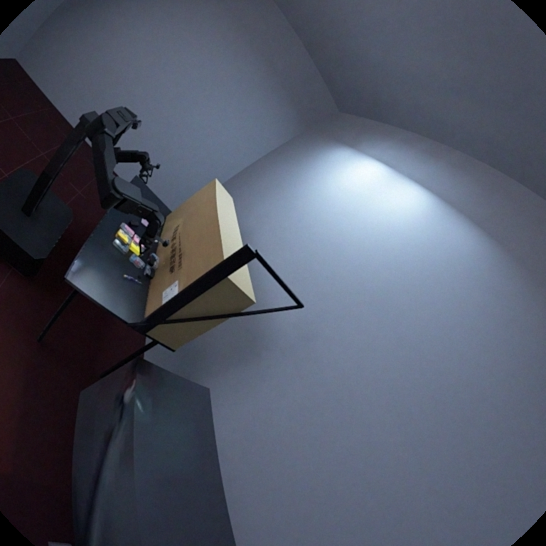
Estimate how far from the lens the spot at [218, 232] is. Give it in meters. A rough figure will do.
Answer:
Roughly 1.10 metres.
Of the spot at [63, 222] and the spot at [164, 335], is the latter farther from the camera? (yes/no)
Answer:
No.
What's the range from the camera to the spot at [124, 252] (meters)? A rough figure will do.
Answer:
Roughly 1.09 metres.
